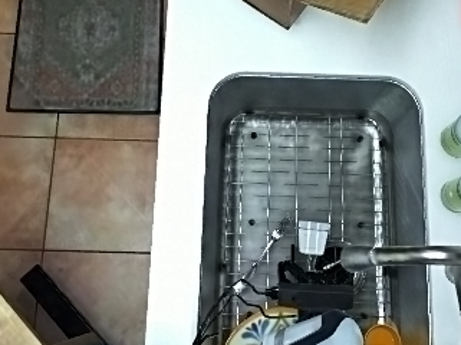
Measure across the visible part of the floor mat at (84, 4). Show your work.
True size ≈ 48.4 cm
Edges: (18, 3), (163, 7)
Size in the image = √((163 − 18)² + (7 − 3)²) = 145 px
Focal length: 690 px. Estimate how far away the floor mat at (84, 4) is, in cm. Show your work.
Depth = focal length × true size ÷ size in the image = 690 × 48.4 ÷ 145 = 230.3 cm
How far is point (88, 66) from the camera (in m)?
2.27
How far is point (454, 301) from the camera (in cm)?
123.8
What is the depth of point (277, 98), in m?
1.49
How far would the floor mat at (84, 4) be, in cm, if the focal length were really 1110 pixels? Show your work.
Depth = focal length × true size ÷ size in the image = 1110 × 48.4 ÷ 145 = 370.5 cm
